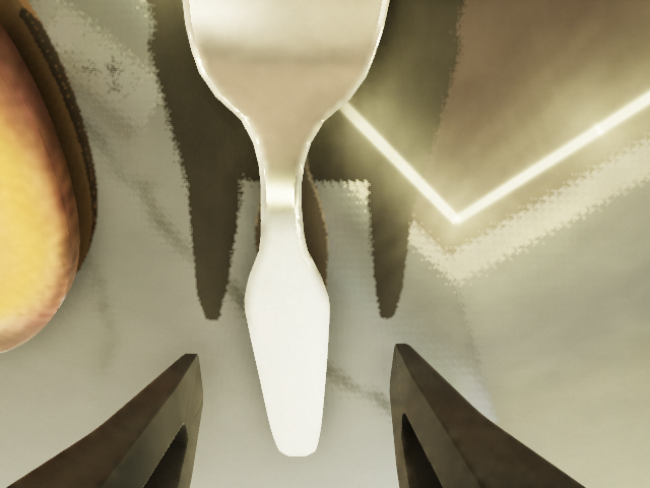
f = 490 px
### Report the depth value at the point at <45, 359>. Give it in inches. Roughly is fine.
5 inches

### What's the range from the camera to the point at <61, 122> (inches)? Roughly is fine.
3 inches

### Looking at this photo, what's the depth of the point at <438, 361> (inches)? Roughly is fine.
5 inches

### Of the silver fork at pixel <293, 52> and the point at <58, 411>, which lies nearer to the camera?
the silver fork at pixel <293, 52>

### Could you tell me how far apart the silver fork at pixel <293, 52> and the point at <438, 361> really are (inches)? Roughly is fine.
3 inches

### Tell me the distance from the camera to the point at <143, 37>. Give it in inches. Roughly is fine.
3 inches

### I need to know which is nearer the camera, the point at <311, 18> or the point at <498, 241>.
the point at <311, 18>

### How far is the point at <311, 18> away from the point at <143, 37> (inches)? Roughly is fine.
1 inch

